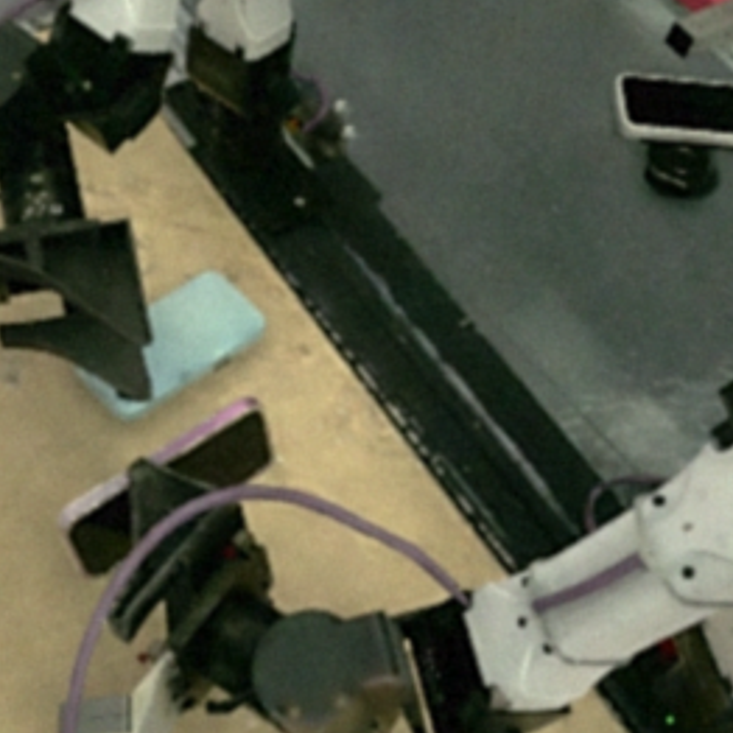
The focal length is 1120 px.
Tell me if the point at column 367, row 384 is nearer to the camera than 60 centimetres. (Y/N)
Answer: N.
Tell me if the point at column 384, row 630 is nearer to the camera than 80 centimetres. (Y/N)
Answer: Y.
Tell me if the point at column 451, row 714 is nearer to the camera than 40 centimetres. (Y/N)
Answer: N.
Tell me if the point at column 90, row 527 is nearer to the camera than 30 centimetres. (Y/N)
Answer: N.
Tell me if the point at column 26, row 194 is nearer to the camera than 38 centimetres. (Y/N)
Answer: N.
